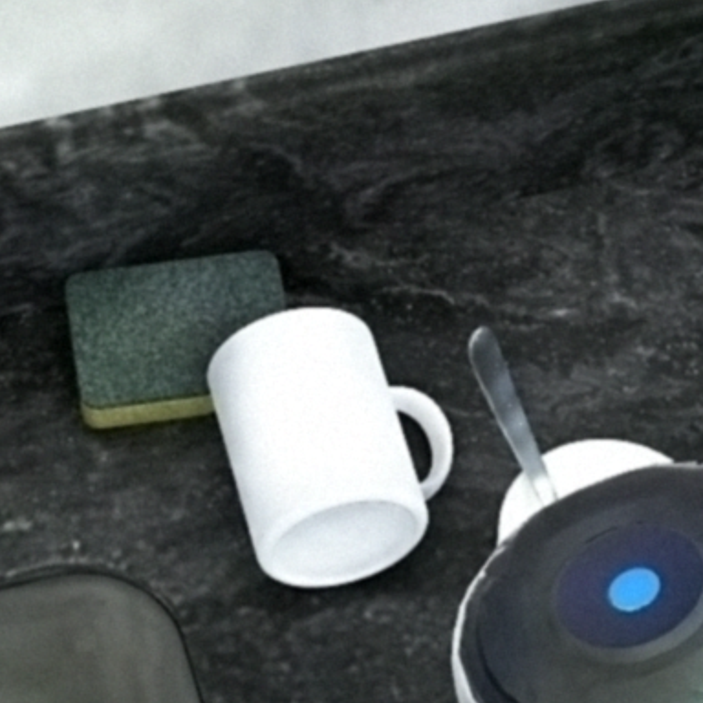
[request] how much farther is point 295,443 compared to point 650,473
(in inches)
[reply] roughly 19.5 in
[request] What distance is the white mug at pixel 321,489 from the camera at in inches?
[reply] roughly 38.7 in
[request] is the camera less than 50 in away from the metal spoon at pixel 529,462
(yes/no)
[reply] yes
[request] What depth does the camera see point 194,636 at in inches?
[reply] roughly 40.2 in
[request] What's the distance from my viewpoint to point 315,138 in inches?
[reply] roughly 42.2 in
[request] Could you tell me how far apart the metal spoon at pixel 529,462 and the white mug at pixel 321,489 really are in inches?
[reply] roughly 3.2 in
